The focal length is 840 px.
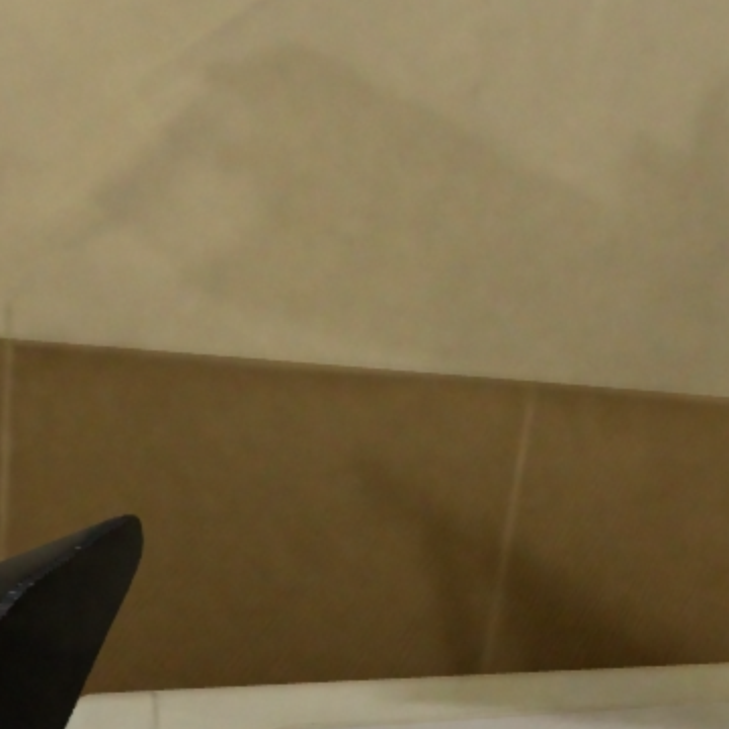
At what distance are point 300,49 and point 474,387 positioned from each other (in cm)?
21.3

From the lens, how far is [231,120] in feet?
1.47

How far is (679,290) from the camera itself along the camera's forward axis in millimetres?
534

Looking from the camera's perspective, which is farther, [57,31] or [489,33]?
[489,33]

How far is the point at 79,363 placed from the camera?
17.59 inches

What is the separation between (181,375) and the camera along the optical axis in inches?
18.17

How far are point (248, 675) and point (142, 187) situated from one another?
0.29 m

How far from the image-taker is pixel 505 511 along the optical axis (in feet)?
1.74

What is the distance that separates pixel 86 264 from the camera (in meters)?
0.44

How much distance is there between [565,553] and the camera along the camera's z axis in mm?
546

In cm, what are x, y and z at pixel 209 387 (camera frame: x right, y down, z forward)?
(-8.6, 1.3, 46.7)

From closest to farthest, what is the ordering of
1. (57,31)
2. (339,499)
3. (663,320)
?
(57,31), (339,499), (663,320)

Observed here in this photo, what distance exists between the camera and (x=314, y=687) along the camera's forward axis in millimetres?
362

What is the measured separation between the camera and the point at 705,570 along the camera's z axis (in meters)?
0.58

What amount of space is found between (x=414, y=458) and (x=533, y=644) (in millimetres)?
163

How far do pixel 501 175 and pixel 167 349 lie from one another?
214 millimetres

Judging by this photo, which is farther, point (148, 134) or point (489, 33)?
point (489, 33)

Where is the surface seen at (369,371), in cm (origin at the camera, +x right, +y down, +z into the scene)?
(0.3, 0.4, 48.9)

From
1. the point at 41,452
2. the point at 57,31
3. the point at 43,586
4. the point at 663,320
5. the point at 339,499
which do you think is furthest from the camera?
the point at 663,320

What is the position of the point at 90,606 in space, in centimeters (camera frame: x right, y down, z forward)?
(-3.5, 3.1, 10.6)

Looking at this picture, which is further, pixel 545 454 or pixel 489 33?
pixel 545 454

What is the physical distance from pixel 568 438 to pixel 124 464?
27.2cm

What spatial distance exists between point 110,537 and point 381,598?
423 mm
